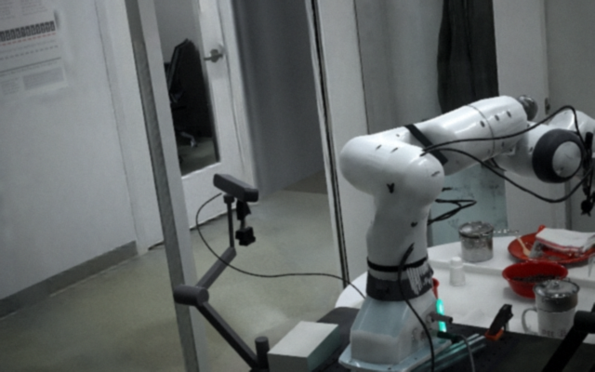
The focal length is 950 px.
Query: Tell me the distance from the viewpoint to the silver canister seen at (x=483, y=246). Reply in plain English.
Result: Looks like 2.67m.
Query: What's the z-distance of the silver lid seen at (x=564, y=288) from the camera? Reply in plain English.
Result: It's roughly 2.08m from the lens.
Query: Need depth of the red bowl seen at (x=520, y=288) from the camera. Reply in plain English.
Result: It's roughly 2.37m from the lens.
